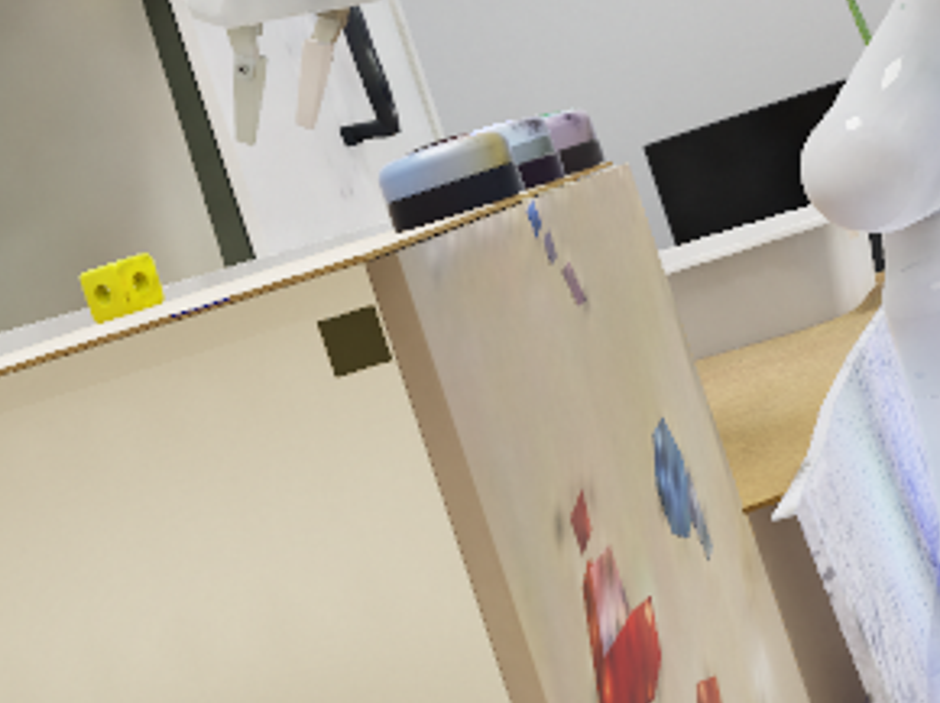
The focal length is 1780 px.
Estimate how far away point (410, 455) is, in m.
0.749
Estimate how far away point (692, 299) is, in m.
1.803
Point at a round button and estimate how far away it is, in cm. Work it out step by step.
Position in the image: (478, 160)
Edges: (386, 200), (514, 157)
Apparent size = sqrt((514 - 386)^2 + (200 - 157)^2) = 135 px
True size ≈ 6.8 cm
Distance = focal length * true size / apparent size = 1780 * 6.8 / 135 = 89.7 cm
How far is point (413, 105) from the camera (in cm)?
210.5
